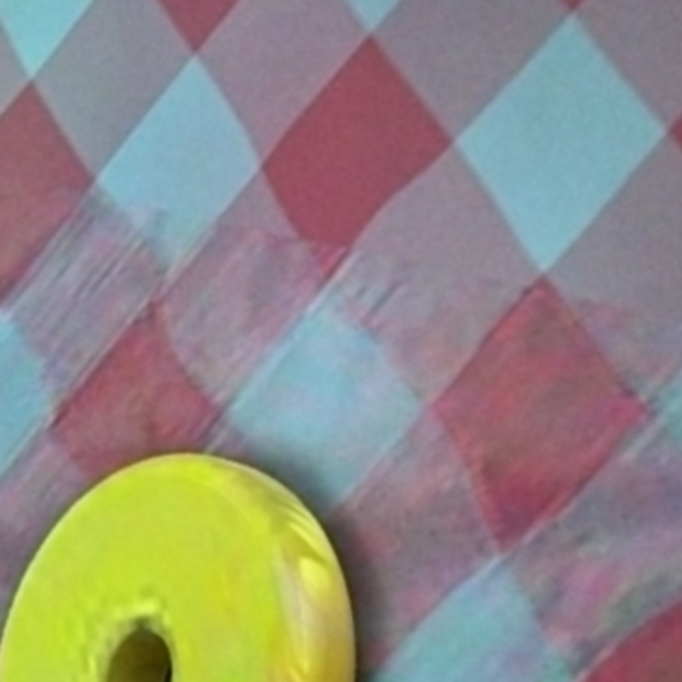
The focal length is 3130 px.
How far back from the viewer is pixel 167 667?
541 mm

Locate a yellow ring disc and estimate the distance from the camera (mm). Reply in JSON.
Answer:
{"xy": [255, 615], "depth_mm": 510}

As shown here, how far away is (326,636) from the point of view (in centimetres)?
50.4

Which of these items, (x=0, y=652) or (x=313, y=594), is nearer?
(x=313, y=594)

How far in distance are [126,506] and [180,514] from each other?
0.045 ft

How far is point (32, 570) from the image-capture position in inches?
21.62

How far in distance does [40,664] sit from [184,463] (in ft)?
0.148

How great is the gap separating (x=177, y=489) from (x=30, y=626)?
0.131ft

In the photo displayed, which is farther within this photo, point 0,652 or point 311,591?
point 0,652

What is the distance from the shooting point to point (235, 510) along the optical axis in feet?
1.700

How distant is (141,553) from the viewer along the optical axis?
1.743ft

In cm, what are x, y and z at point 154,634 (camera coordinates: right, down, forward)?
(-3.1, 4.9, 53.0)

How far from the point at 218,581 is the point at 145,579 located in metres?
0.017

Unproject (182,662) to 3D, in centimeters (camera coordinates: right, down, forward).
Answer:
(-2.6, 5.3, 51.9)

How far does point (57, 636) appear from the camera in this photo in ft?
1.775

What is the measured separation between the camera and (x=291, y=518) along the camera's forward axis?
51.5cm

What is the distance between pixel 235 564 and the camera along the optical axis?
515 mm
